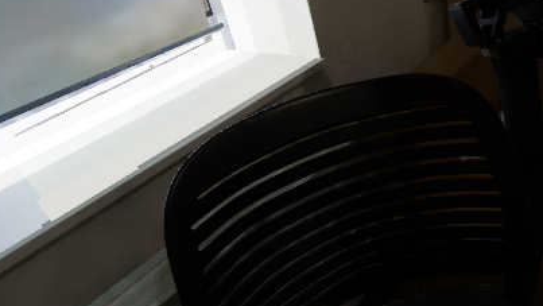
less depth (the surface at (x=523, y=285) vs the surface at (x=345, y=100)): The surface at (x=345, y=100).
the black chair seen at (x=534, y=219) depth estimate: 22 inches.
distance from camera to the surface at (x=305, y=209): 23 inches.
distance camera to the surface at (x=380, y=153): 35 inches.
distance from camera to the surface at (x=539, y=43): 19 inches.
